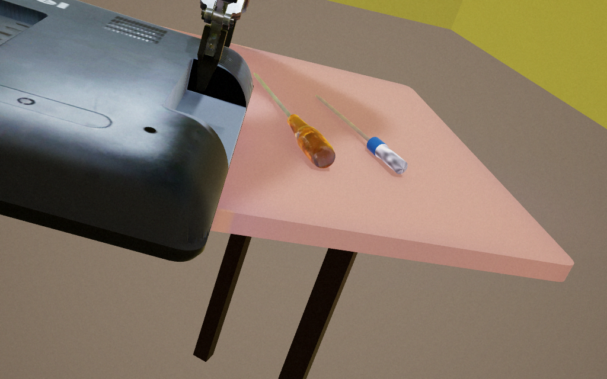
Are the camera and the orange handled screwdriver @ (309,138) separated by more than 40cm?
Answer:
yes
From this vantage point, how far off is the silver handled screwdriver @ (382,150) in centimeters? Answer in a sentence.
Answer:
The range from the camera to the silver handled screwdriver @ (382,150) is 69.1cm.
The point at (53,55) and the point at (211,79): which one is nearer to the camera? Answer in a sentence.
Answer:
The point at (53,55) and the point at (211,79) differ in depth, and the closer of them is the point at (53,55).
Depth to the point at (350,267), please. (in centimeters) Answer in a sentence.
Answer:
By my estimate, the point at (350,267) is 64.5cm from the camera.
